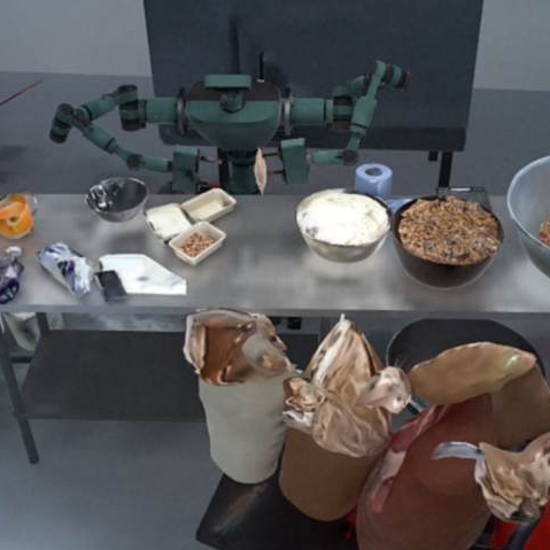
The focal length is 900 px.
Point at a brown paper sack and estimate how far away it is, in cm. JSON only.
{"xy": [492, 389], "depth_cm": 214.8}
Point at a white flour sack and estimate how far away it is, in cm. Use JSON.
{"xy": [239, 427], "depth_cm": 253.0}
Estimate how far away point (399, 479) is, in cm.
215.2
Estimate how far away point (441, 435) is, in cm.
218.2
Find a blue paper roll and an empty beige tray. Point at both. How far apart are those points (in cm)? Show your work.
Blue paper roll: pixel (364, 179), depth ≈ 304.9 cm
Empty beige tray: pixel (218, 199), depth ≈ 328.0 cm
Gap across the image ≈ 50.4 cm
Depth gap = 328.0 - 304.9 = 23.1 cm
Total distance = sqrt(gap across the image^2 + depth gap^2) = sqrt(50.4^2 + 23.1^2) = 55.4 cm
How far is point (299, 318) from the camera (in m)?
3.889
